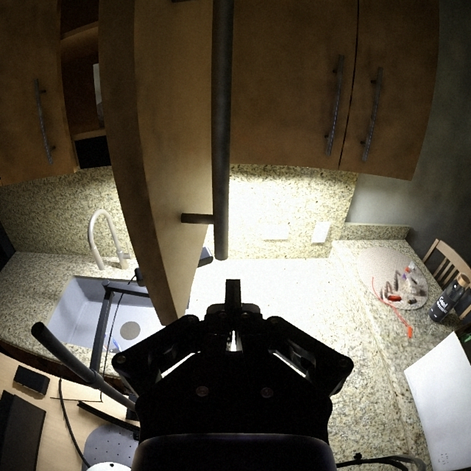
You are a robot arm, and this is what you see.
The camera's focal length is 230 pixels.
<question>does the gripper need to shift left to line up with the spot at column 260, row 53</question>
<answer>No.</answer>
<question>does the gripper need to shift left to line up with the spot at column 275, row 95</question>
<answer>No.</answer>
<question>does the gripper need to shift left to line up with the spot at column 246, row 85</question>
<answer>No.</answer>
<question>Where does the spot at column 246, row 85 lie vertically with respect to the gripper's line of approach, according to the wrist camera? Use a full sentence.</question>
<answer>In the gripper frame, the spot at column 246, row 85's up/down displacement from the approach line is 9.7 inches up.</answer>
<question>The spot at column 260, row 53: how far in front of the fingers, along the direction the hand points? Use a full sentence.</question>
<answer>Looking down the gripper's axis, the fingertips are behind the spot at column 260, row 53 by 12.3 inches.</answer>
